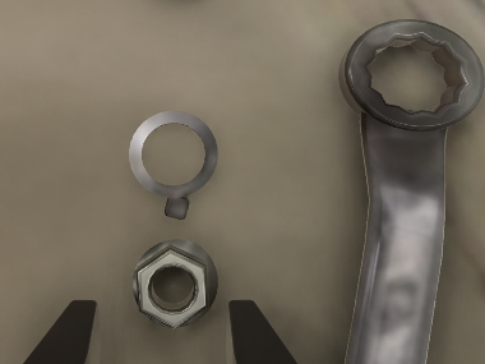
Where does the metal wrench sit laterally compared with the fingertips, in m? Positive means right.
=> 0.04
how far forward along the gripper's pointing direction is the small metal washer relative to the finger tips
Use m.
=> 0.02
How far is the hexagonal flange nut at (203, 291) from the end effector fingertips, in m?
=> 0.01
Along the gripper's pointing direction, how far is the fingertip plane from the metal wrench, in m?
=> 0.02
The spot at (102, 303): still ahead of the fingertips after they advance 0.022 m in the direction they face?
=> no
Is the spot at (118, 174) or the spot at (466, 203) nearer my end effector?
=> spot at (118, 174)
What lateral offset separates the spot at (102, 303) from the gripper's fingertips, in m? Use signs: + is right.
=> -0.01
